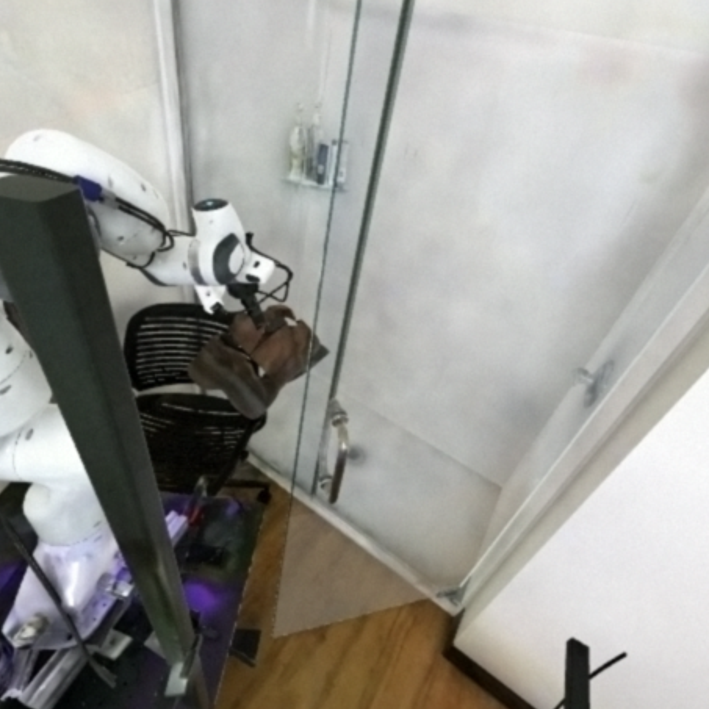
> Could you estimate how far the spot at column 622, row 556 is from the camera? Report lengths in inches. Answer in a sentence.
Relative to the camera, the spot at column 622, row 556 sits at a depth of 31.8 in.
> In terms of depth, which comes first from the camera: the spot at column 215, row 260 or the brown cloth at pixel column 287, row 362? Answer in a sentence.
Depth-wise, of the spot at column 215, row 260 and the brown cloth at pixel column 287, row 362, the nearer is the spot at column 215, row 260.
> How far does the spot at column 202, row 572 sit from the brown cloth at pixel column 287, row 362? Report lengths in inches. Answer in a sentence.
The straight-line distance between the brown cloth at pixel column 287, row 362 and the spot at column 202, row 572 is 20.4 in.
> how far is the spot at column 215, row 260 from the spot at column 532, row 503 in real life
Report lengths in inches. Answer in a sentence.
The distance separating the spot at column 532, row 503 and the spot at column 215, row 260 is roughly 48.0 in.
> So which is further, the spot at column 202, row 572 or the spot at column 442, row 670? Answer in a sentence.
Between the spot at column 202, row 572 and the spot at column 442, row 670, the more distant from the lens is the spot at column 442, row 670.
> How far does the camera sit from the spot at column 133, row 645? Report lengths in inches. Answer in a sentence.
In this image, the depth of the spot at column 133, row 645 is roughly 28.2 in.
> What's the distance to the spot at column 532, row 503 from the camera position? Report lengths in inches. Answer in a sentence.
The estimated depth of the spot at column 532, row 503 from the camera is 48.5 in.
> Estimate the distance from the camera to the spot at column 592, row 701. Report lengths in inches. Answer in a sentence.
From the look of it, the spot at column 592, row 701 is 42.1 in from the camera.
